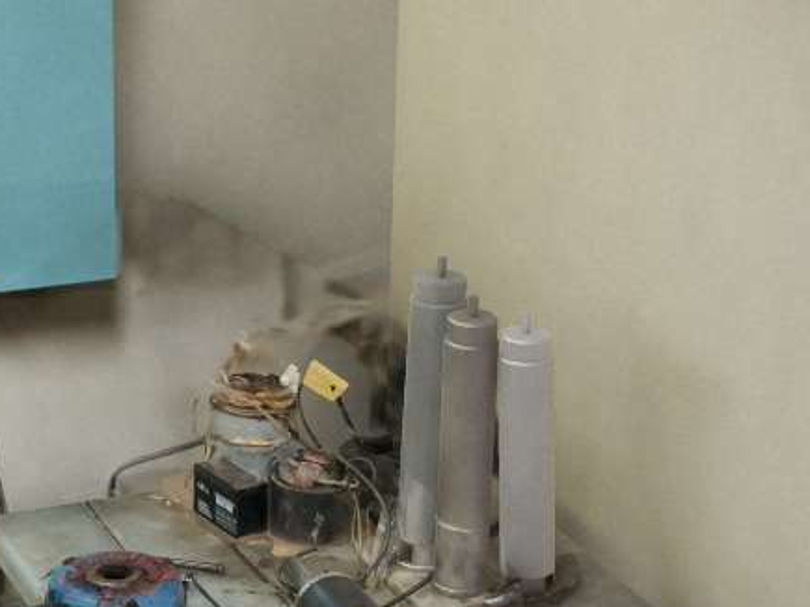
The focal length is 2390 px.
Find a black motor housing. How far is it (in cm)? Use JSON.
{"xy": [315, 524], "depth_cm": 418.9}
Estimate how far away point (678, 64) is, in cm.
393.8
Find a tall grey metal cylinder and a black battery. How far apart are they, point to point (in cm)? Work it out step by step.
Tall grey metal cylinder: at (459, 580), depth ≈ 400.7 cm
Black battery: at (213, 486), depth ≈ 425.7 cm
Offset in the image plane ≈ 43.6 cm
Depth offset = 425.7 - 400.7 = 25.0 cm
Total distance = √(offset in the image plane² + depth offset²) = √(43.6² + 25.0²) = 50.3 cm
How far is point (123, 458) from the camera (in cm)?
502.2
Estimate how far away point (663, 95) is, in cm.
399.3
